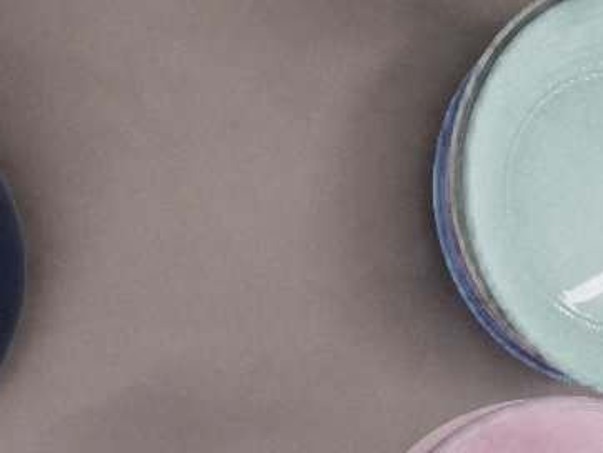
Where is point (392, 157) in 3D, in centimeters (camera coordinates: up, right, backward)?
(3.6, 4.9, -29.6)

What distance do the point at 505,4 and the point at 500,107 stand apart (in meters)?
0.092

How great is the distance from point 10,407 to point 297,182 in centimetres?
17.0

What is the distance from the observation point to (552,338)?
24.8cm

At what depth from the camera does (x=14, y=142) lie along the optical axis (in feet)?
0.876

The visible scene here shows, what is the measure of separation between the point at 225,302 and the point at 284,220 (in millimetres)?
50

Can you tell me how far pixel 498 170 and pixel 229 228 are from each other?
13.6cm

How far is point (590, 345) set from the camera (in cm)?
25.7

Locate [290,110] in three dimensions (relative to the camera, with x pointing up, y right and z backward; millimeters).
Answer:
(59, -5, -290)

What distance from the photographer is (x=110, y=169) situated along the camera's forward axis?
0.272 m

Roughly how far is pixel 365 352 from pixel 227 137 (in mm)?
130

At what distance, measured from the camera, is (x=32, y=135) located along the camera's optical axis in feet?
0.882

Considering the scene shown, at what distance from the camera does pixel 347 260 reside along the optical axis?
285 millimetres

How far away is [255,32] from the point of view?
292 millimetres

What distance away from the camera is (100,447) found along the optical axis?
25.6 centimetres

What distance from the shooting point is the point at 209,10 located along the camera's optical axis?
29.0 cm

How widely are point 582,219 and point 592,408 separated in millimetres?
137

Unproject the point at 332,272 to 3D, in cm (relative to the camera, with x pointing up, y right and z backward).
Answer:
(-2.4, 1.6, -28.3)
